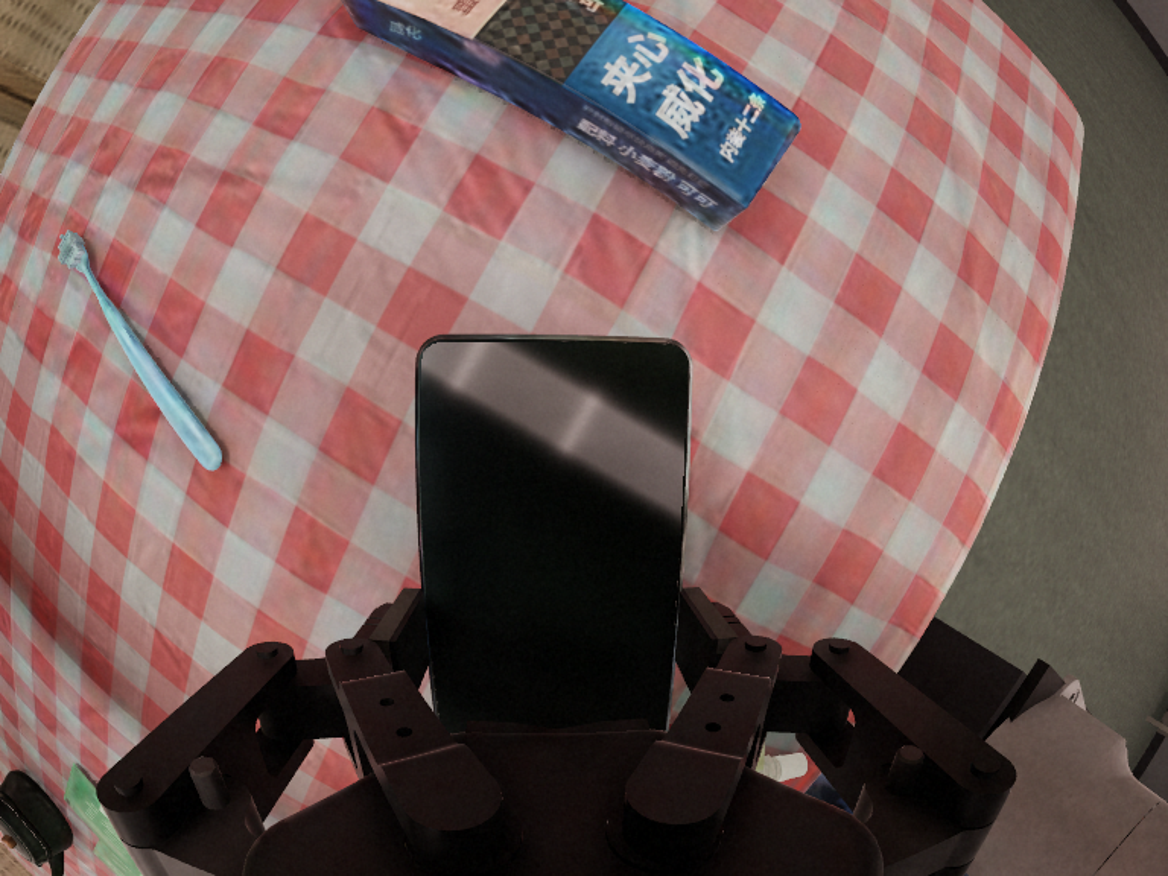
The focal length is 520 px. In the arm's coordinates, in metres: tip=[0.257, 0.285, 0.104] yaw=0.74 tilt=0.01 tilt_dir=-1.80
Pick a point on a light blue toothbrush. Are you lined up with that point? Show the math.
Light blue toothbrush: pixel (186, 417)
Where the gripper would land: (551, 546)
Error right in the image ~ -0.175 m
Error up in the image ~ 0.056 m
Image right, in the arm's axes = (cos(yaw), sin(yaw)) = (cos(0.74), sin(0.74)) = (0.738, 0.674)
Image up, in the arm's axes = (-sin(yaw), cos(yaw)) = (-0.674, 0.738)
Move = error right * image right + error up * image up = -0.175 * (0.738, 0.674) + 0.056 * (-0.674, 0.738) = (-0.167, -0.077) m
New position = tip + move = (0.257, 0.285) + (-0.167, -0.077) = (0.090, 0.208) m
Distance to move = sqrt((-0.167)**2 + (-0.077)**2) = 0.184 m
Lined up (within 0.02 m)? 0.184 >= 0.02, so no
